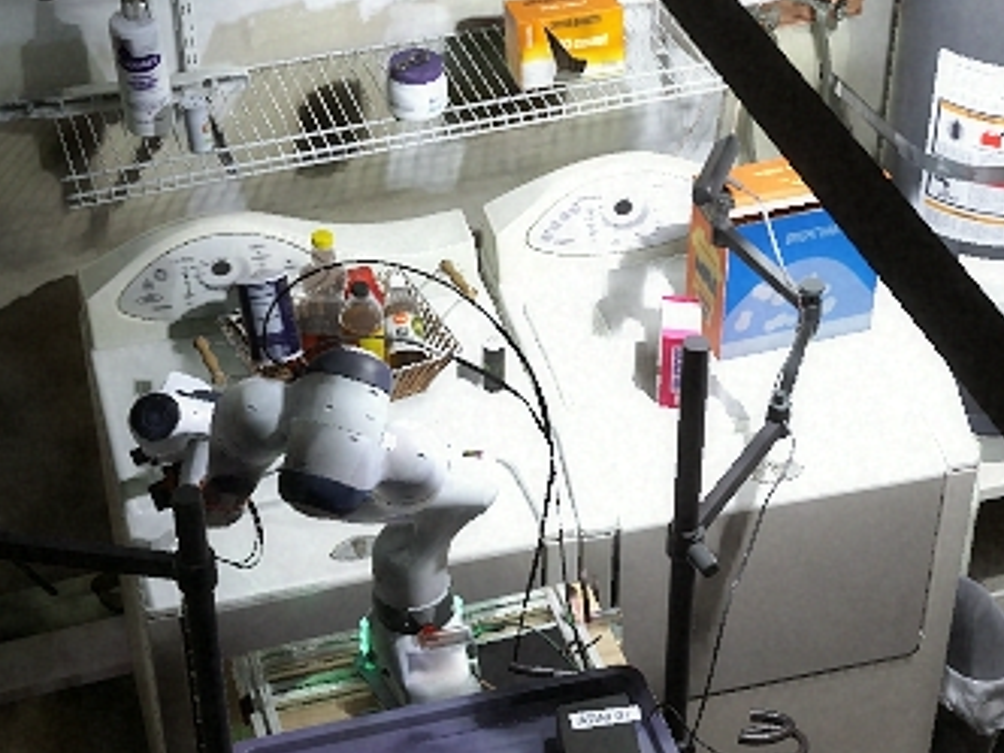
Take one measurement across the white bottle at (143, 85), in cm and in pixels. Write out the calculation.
Physical size ≈ 20.5 cm
Endpoints: (132, 15), (152, 135)
Size in pixels = √((152 − 132)² + (135 − 15)²) = 122 px
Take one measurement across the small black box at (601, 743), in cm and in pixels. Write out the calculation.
Physical size ≈ 10.6 cm
Endpoints: (559, 752), (637, 737)
Size in pixels = √((637 − 559)² + (752 − 737)²) = 79 px
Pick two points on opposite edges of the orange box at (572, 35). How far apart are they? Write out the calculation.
Physical size ≈ 20.0 cm
Endpoints: (505, 46), (622, 28)
Size in pixels = √((622 − 505)² + (46 − 28)²) = 118 px
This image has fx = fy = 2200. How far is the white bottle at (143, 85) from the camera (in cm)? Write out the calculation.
Depth = focal length × physical size / size in pixels = 2200 × 20.5 / 122 = 369.7 cm
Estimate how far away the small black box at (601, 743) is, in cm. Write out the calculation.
Depth = focal length × physical size / size in pixels = 2200 × 10.6 / 79 = 295.2 cm
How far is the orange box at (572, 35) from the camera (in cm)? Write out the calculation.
Depth = focal length × physical size / size in pixels = 2200 × 20.0 / 118 = 372.9 cm
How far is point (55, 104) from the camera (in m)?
3.649
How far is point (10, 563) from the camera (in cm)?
429.1
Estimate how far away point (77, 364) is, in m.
4.056
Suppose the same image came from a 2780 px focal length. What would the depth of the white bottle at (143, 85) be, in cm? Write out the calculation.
Depth = focal length × physical size / size in pixels = 2780 × 20.5 / 122 = 467.1 cm
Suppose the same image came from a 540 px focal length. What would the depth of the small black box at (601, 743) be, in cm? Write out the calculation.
Depth = focal length × physical size / size in pixels = 540 × 10.6 / 79 = 72.5 cm
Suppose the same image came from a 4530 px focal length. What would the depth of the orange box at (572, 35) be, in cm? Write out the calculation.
Depth = focal length × physical size / size in pixels = 4530 × 20.0 / 118 = 767.8 cm
